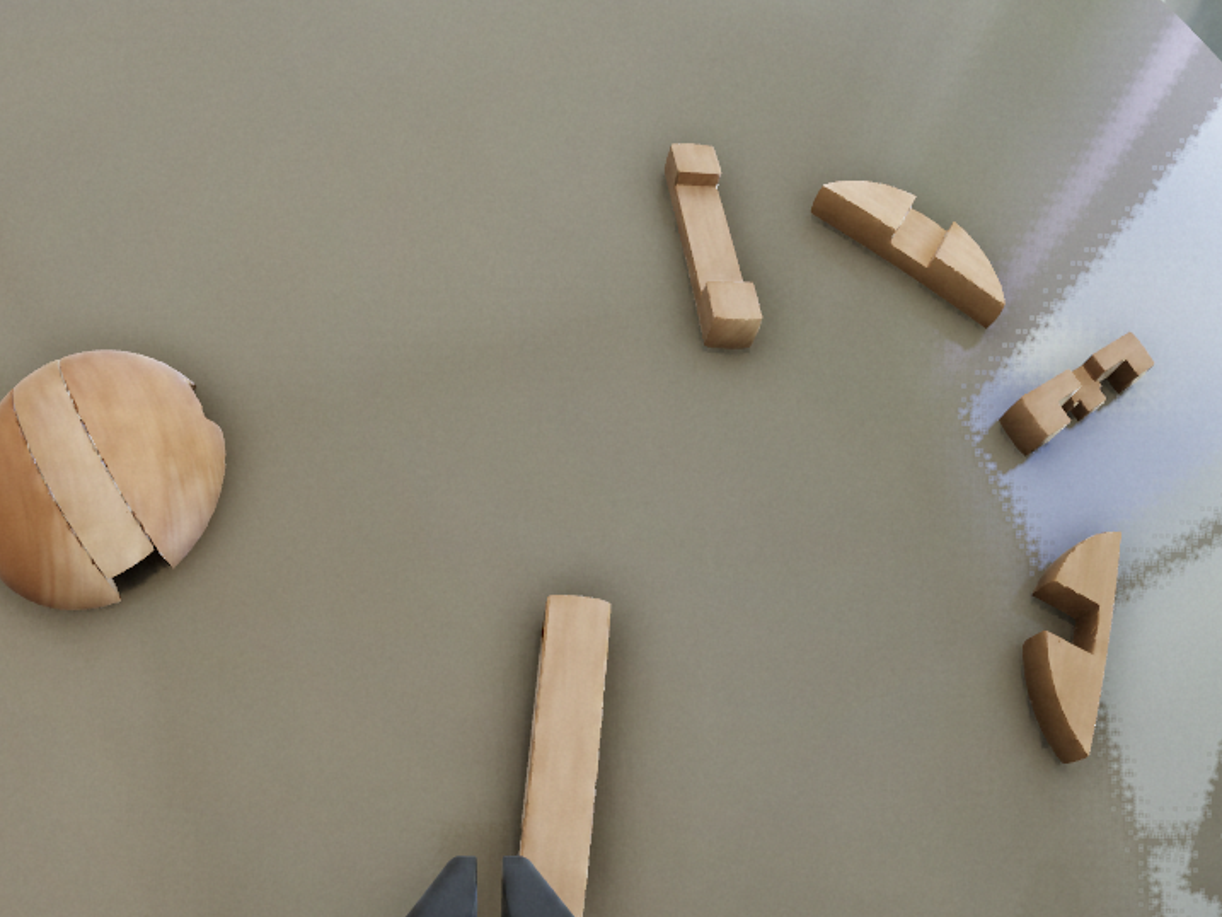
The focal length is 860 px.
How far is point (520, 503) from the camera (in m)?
0.168
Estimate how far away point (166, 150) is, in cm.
20.5
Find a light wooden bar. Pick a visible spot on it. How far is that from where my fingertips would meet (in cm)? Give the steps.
Where the fingertips would meet: at (489, 895), depth ≈ 10.5 cm
Light wooden bar: at (571, 733), depth ≈ 14.1 cm
Ahead = object depth - fingertip depth = 14.1 - 10.5 = 3.6 cm
Right of the fingertips ≈ 1.4 cm
Down from the fingertips ≈ -1.4 cm
Total distance = √(ahead² + right² + down²) = √(3.6² + 1.4² + (-1.4)²) = 4.1 cm
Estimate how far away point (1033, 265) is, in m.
0.199
